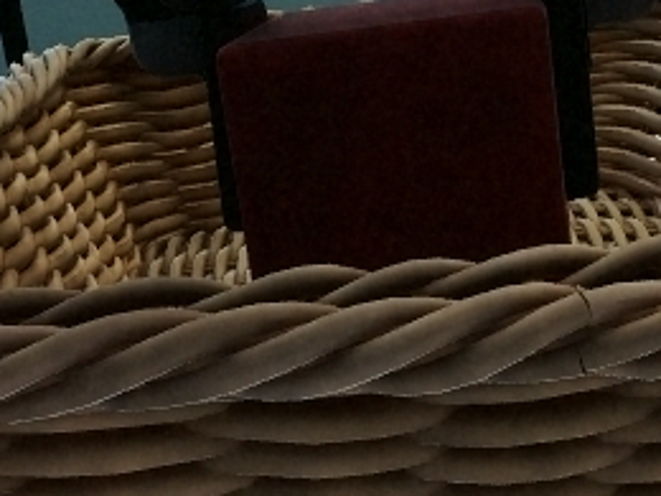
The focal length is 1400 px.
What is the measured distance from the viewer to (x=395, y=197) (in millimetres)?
213

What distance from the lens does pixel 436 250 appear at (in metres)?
0.21

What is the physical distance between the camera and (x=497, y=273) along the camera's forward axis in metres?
0.14

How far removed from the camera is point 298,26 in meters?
0.23

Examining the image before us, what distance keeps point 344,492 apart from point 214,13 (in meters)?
0.10

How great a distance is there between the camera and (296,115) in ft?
0.69

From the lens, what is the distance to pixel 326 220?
8.48 inches

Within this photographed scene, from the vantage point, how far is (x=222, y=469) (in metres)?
0.14

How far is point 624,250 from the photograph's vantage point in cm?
13.9

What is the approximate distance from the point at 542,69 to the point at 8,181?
5.59 inches

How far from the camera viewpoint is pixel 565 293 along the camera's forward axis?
136mm

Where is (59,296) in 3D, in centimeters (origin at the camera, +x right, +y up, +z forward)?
(-2.7, -0.5, 14.0)

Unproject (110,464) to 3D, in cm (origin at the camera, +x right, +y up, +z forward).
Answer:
(-2.2, -2.2, 14.1)

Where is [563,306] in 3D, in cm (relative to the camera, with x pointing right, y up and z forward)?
(2.2, -0.6, 13.2)
